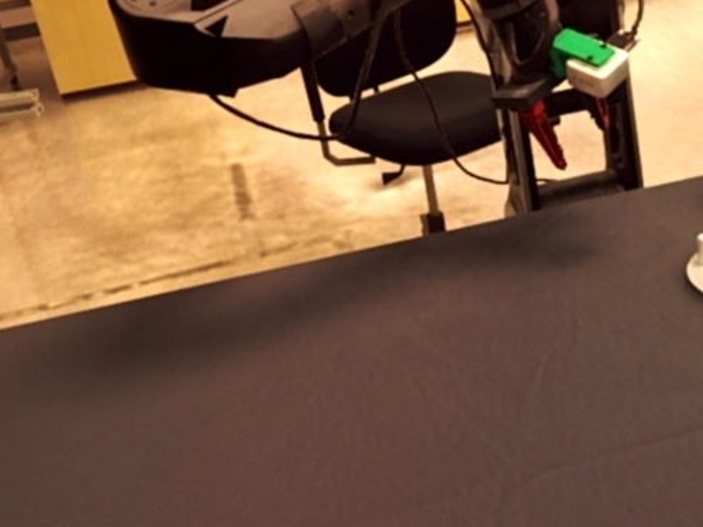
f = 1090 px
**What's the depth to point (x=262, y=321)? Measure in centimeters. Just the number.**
102.4

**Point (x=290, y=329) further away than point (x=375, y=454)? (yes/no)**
yes

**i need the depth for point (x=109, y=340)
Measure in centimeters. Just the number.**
104.9

